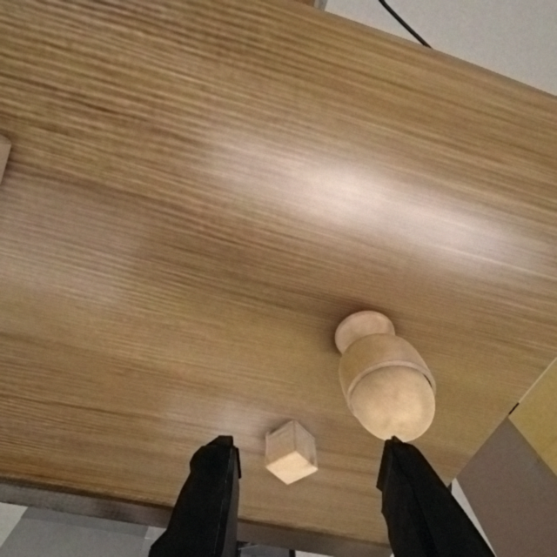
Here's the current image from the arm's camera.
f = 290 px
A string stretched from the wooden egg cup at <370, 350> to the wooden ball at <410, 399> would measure 0.030 meters.
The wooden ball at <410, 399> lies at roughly 0.137 meters from the camera.
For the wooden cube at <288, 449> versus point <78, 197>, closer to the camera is point <78, 197>.
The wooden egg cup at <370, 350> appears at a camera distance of 0.158 meters.
